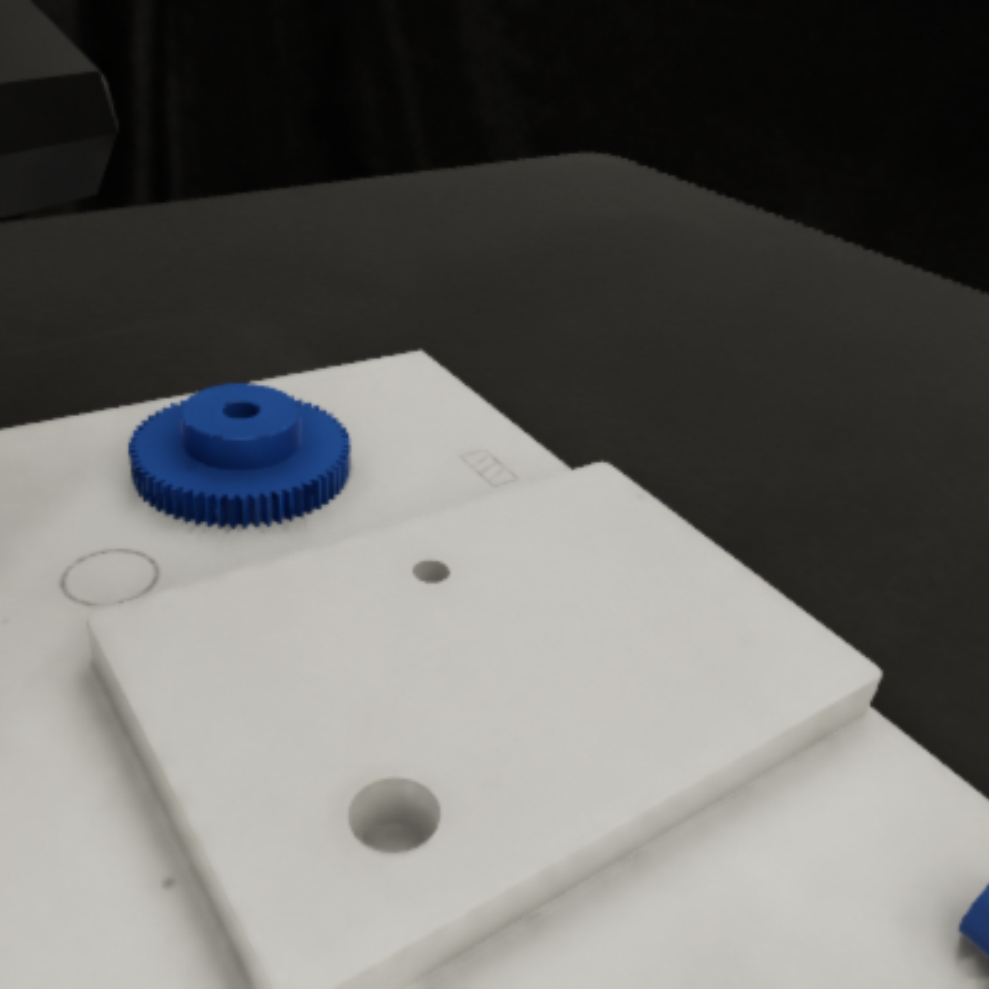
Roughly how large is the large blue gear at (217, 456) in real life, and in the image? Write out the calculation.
Real span ~ 6.2 cm
Edge pixels: (129, 456), (351, 456)
Span in the image = 351 - 129 = 222 px
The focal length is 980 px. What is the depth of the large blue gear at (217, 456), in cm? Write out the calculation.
Depth = focal length * real span / span in the image = 980 * 6.2 / 222 = 27.4 cm
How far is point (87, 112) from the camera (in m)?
0.210
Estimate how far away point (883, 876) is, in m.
0.200
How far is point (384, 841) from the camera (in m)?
0.192
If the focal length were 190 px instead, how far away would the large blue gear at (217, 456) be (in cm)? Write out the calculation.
Depth = focal length * real span / span in the image = 190 * 6.2 / 222 = 5.3 cm
